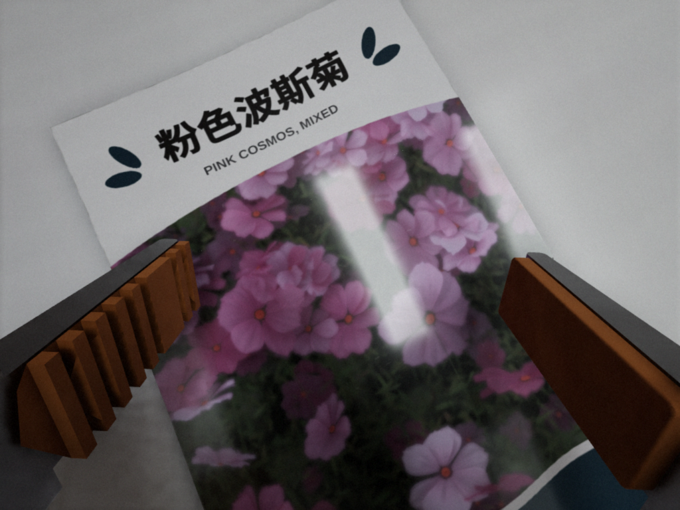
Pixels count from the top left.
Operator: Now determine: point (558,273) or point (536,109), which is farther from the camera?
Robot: Point (536,109).
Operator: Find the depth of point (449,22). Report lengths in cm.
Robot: 10.5 centimetres.
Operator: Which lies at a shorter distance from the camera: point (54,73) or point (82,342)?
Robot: Point (82,342).
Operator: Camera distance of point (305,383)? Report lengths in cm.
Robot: 8.6 centimetres.
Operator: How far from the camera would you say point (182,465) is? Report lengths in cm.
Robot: 8.8 centimetres.
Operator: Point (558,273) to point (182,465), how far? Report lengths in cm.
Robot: 10.1 centimetres.
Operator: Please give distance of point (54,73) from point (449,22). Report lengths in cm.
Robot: 12.6 centimetres.
